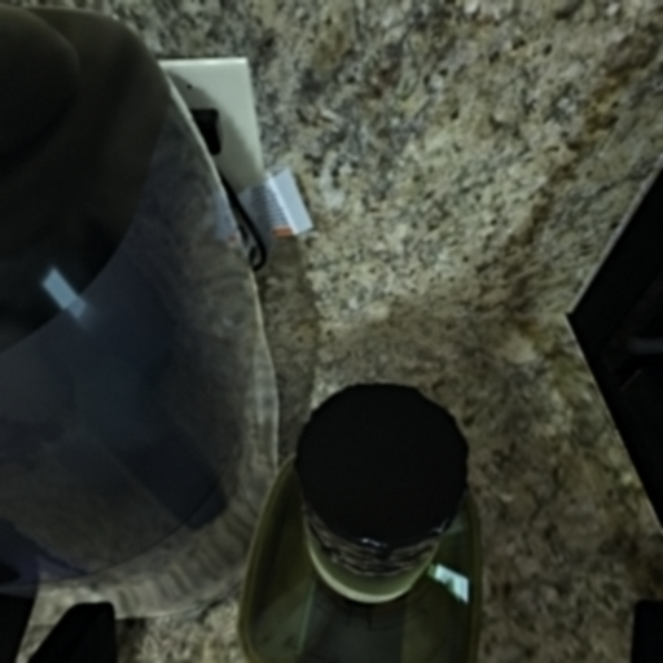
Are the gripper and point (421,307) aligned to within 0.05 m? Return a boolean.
False

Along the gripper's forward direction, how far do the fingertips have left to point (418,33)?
About 0.204 m

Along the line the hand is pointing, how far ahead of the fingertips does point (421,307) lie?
About 0.388 m

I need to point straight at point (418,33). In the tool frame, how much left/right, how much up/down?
Right 0.045 m and up 0.209 m

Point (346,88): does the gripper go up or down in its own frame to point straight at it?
Up

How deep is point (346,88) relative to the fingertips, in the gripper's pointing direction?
About 0.225 m

